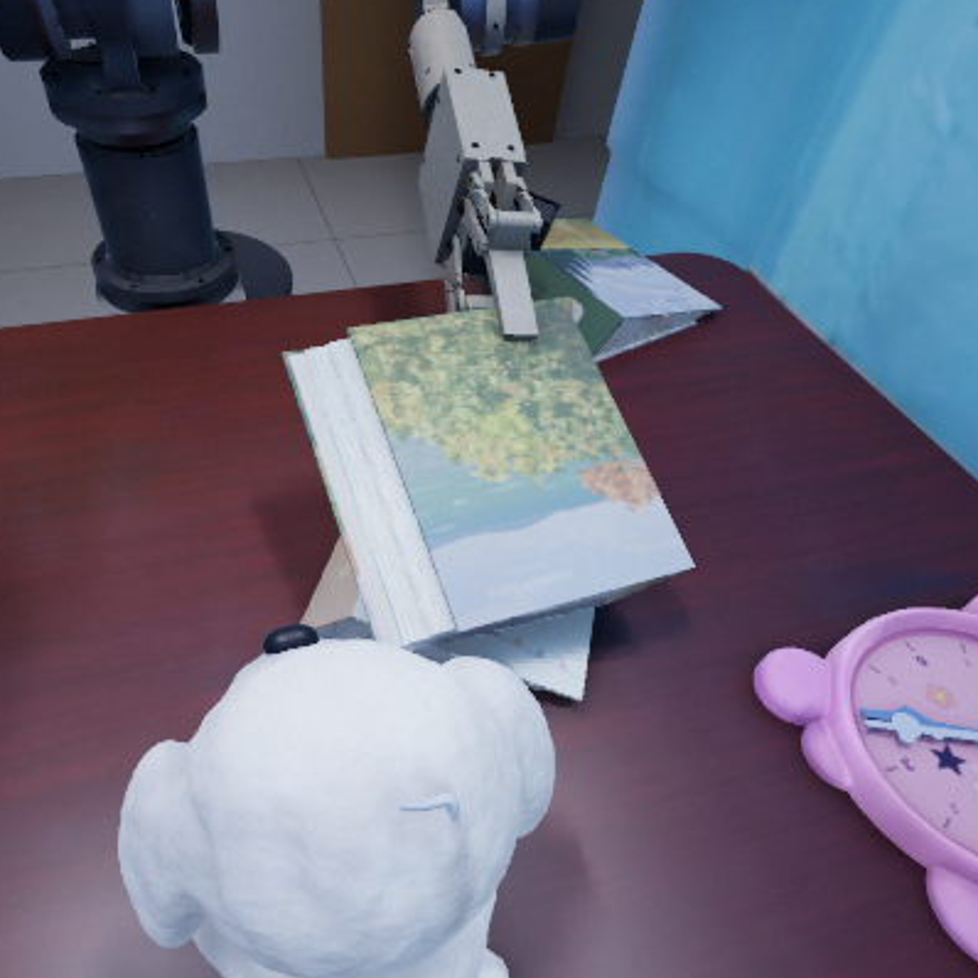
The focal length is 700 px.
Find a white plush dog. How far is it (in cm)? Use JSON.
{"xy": [313, 910], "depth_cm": 15.6}
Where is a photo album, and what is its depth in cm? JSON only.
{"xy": [524, 519], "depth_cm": 36.1}
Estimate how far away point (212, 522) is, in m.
0.460
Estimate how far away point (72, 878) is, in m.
0.325
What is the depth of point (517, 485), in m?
0.368
